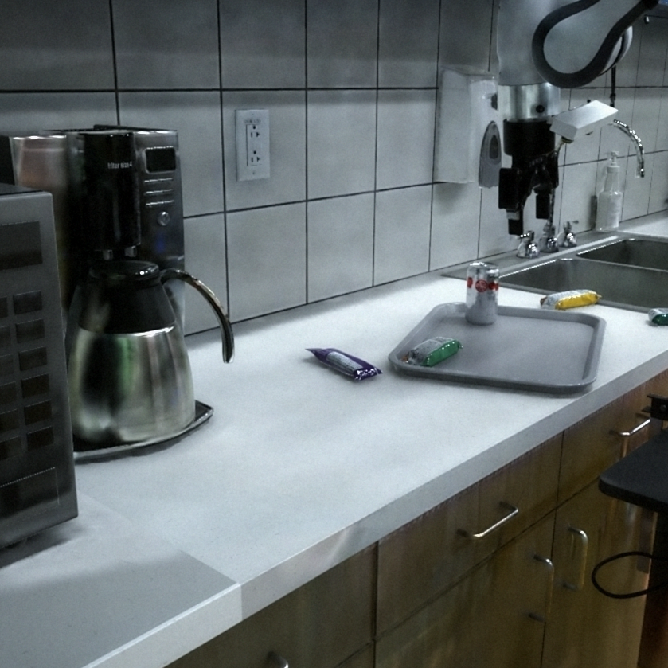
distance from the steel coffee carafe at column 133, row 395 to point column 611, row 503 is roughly 0.87 m
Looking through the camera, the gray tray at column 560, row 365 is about 1.29 m away.
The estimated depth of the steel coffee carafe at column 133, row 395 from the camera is 0.95 m.
